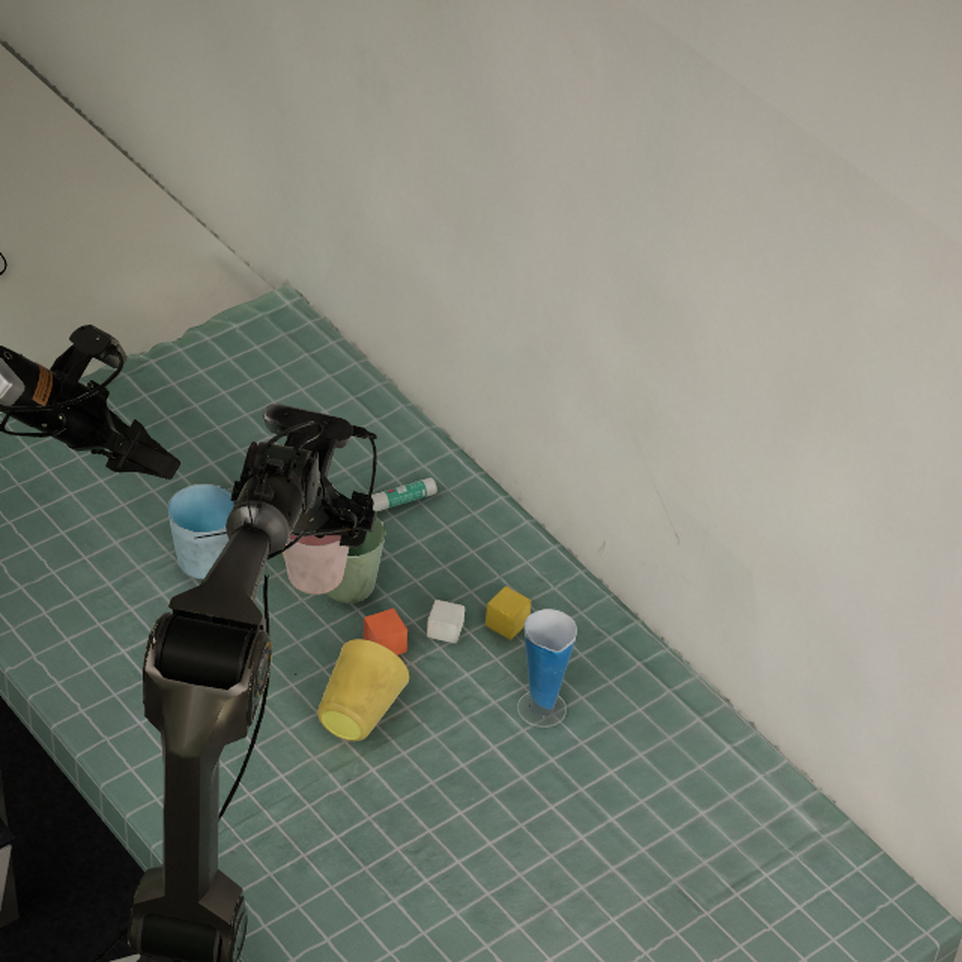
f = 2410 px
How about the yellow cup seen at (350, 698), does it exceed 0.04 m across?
Yes
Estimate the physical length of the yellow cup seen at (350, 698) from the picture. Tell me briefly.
About 0.10 m, I think.
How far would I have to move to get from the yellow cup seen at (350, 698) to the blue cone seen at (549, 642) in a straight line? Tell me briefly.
Best guess: 0.21 m.
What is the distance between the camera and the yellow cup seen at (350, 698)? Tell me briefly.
Around 2.42 m.
